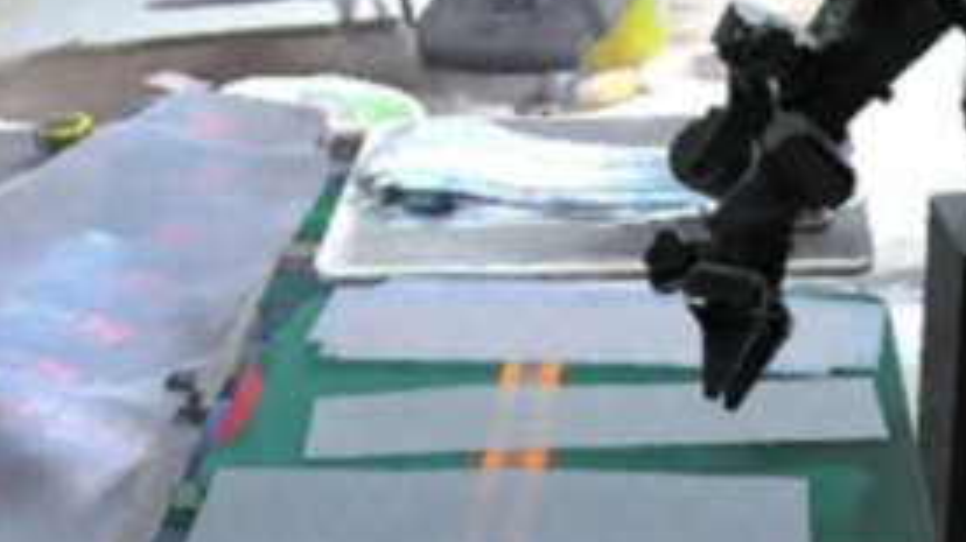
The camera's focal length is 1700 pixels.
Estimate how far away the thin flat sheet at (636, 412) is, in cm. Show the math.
True size ≈ 47.9 cm
Edge pixels: (312, 424), (877, 404)
Size in pixels = √((877 - 312)² + (424 - 404)²) = 565 px
Distance from the camera = focal length × true size / size in pixels = 1700 × 47.9 / 565 = 144.1 cm
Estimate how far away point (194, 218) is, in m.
1.810
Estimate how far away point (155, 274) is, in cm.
172.8
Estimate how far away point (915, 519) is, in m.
1.290
